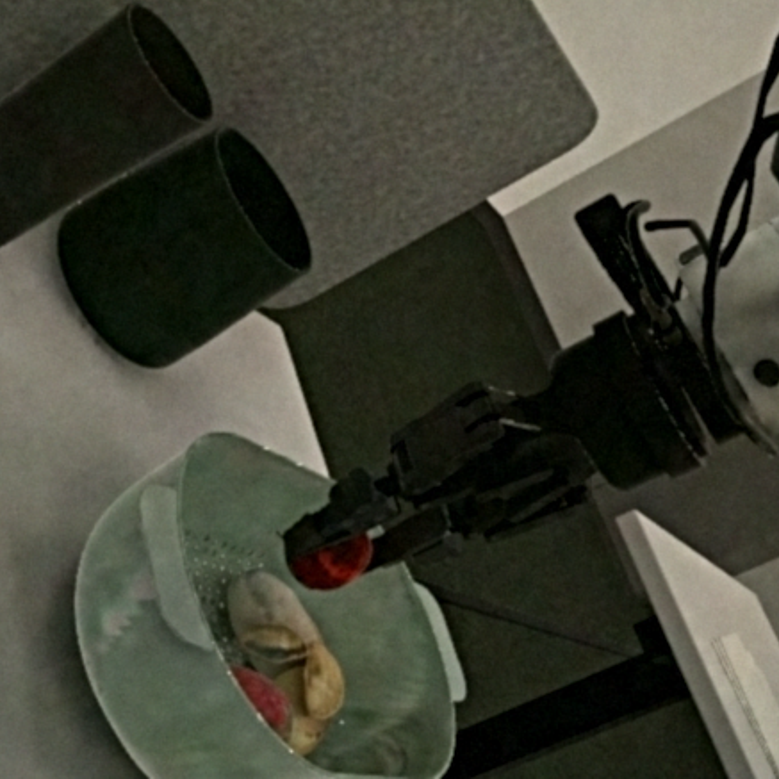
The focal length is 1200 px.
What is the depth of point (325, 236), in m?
0.953
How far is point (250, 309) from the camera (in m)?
0.757
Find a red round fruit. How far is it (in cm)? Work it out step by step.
Pixel: (327, 576)
Endpoints: (289, 571), (368, 558)
Apparent size = √((368 − 289)² + (571 − 558)²) = 80 px
True size ≈ 4.1 cm
Depth = focal length × true size ÷ apparent size = 1200 × 4.1 ÷ 80 = 61.5 cm
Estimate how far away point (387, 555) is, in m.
0.630
